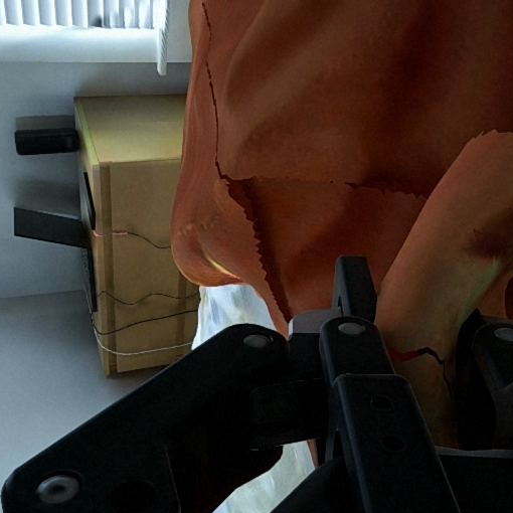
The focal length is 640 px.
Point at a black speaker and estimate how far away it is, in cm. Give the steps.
Position in the image: (27, 139)
Endpoints: (15, 143), (78, 139)
Apparent size = sqrt((78 - 15)**2 + (143 - 139)**2) = 63 px
Real size ~ 18.8 cm
Depth = focal length * real size / apparent size = 640 * 18.8 / 63 = 191.0 cm
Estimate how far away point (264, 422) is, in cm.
12.1
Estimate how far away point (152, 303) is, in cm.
207.2
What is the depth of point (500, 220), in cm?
12.9
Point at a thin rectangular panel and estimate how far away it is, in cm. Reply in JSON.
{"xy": [41, 235], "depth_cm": 201.3}
